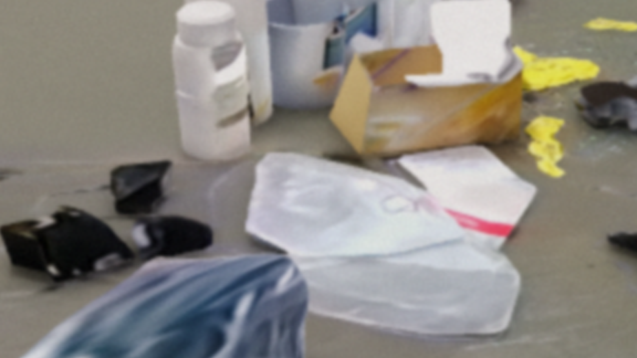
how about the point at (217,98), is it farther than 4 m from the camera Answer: no
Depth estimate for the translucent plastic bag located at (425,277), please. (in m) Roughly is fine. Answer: 1.4 m
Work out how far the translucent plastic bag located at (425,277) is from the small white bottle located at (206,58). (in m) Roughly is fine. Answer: 0.4 m
